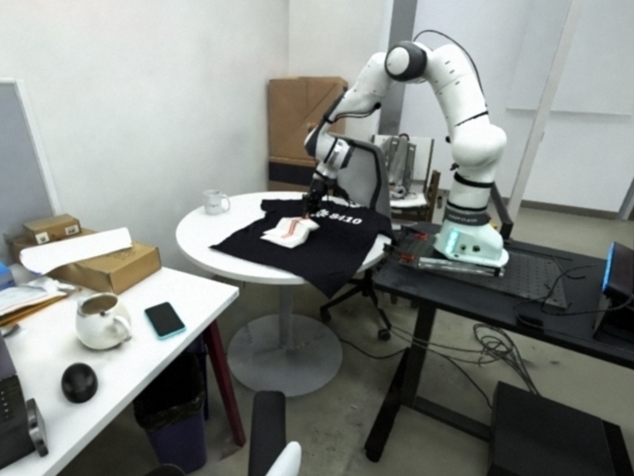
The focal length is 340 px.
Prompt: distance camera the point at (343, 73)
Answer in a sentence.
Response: Its depth is about 2.60 metres.

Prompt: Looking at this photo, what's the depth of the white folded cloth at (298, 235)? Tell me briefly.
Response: About 1.32 metres from the camera.

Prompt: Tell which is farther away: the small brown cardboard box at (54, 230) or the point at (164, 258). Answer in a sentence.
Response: The point at (164, 258) is deeper.

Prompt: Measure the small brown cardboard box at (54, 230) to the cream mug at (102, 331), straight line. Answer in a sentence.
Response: The distance is about 0.55 metres.

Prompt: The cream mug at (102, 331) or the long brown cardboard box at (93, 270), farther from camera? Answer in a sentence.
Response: The more distant is the long brown cardboard box.

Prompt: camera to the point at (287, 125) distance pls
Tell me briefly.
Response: Somewhere near 2.51 metres.

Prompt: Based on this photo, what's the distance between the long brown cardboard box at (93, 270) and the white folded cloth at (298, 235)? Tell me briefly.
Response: About 0.68 metres, straight-line.

